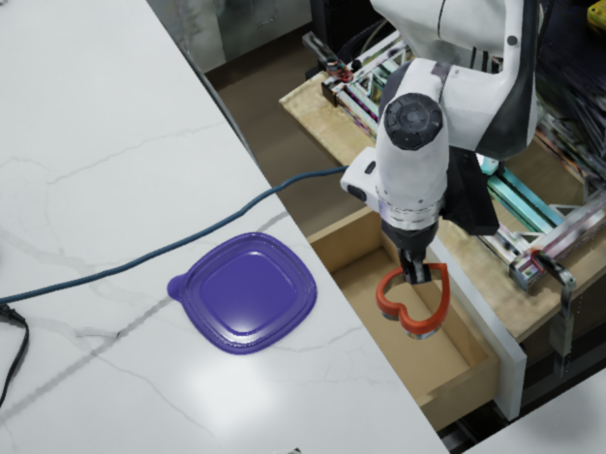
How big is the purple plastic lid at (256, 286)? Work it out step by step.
Actual size ≈ 17.4 cm
Edges: (197, 330), (298, 256)
Size in pixels = √((298 - 197)² + (330 - 256)²) = 125 px
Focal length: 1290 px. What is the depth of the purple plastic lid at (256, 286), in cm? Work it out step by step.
Distance from the camera = focal length · actual size / size in pixels = 1290 · 17.4 / 125 = 179.6 cm
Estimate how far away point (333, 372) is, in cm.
172.5
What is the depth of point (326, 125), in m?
2.20
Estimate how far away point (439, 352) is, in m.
1.95
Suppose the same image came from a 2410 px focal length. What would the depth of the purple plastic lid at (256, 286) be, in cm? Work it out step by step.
Distance from the camera = focal length · actual size / size in pixels = 2410 · 17.4 / 125 = 335.5 cm
